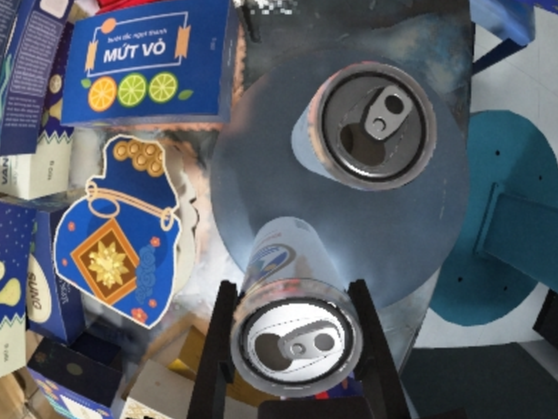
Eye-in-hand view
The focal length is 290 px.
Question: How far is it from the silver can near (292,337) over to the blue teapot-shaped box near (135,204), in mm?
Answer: 156 mm.

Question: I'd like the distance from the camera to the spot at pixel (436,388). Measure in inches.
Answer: 27.5 in.

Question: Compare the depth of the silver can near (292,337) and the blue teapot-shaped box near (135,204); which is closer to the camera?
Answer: The silver can.

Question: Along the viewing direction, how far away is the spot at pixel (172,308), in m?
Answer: 0.264 m.

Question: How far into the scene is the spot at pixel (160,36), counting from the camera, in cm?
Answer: 17.2 cm.

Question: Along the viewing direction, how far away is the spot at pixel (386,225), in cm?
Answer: 24.7 cm.

